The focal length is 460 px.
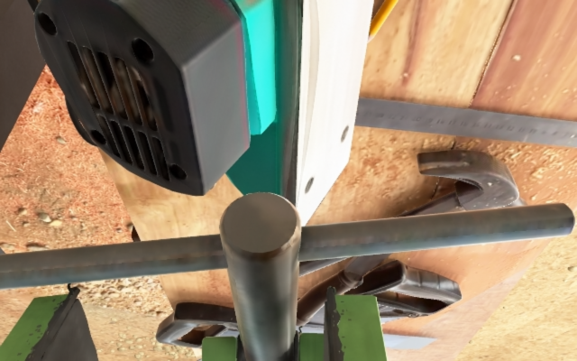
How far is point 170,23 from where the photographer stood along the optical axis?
13.0cm

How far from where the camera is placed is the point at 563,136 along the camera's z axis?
1.272 feet

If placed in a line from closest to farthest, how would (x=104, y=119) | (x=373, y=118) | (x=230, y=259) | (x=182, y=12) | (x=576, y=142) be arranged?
(x=230, y=259)
(x=182, y=12)
(x=104, y=119)
(x=373, y=118)
(x=576, y=142)

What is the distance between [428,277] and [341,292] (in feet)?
0.358

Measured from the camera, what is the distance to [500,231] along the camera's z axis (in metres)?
0.075

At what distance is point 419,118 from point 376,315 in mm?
314

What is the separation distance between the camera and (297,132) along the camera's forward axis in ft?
0.686

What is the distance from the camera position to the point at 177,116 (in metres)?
0.144

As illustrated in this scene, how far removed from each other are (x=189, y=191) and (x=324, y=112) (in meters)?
0.082

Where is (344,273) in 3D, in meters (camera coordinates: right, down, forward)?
(0.067, 0.112, 0.548)

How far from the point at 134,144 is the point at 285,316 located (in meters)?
0.112

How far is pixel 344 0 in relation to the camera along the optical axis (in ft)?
0.621

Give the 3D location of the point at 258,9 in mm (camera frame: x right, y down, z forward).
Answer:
(-10, -58, 155)

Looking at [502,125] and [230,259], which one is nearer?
[230,259]

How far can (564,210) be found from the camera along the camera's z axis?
7.5 centimetres

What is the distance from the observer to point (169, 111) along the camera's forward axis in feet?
0.472

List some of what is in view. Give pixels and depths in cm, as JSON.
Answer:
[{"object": "try square", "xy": [475, 123], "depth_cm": 37.3}]

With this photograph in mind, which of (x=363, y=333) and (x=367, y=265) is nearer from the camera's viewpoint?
(x=363, y=333)
